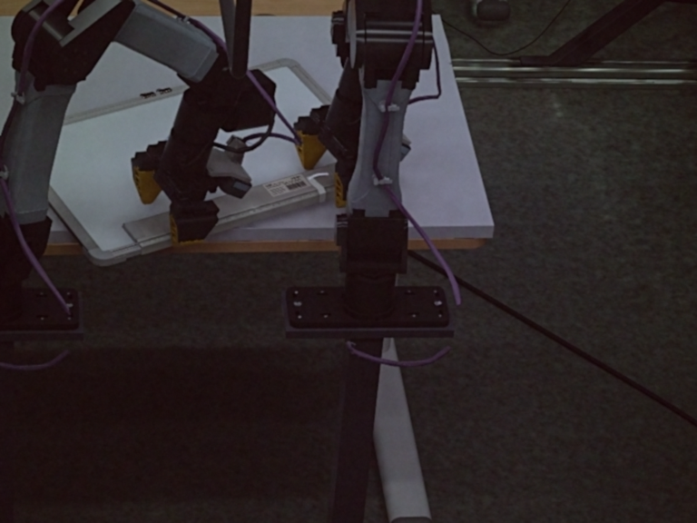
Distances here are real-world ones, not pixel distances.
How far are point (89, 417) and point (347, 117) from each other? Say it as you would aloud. Eighty-four centimetres.
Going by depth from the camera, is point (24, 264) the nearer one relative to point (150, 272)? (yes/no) Yes.
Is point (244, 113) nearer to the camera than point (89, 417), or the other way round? Point (244, 113).
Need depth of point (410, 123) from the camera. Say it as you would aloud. Three hundred sixty-two centimetres.
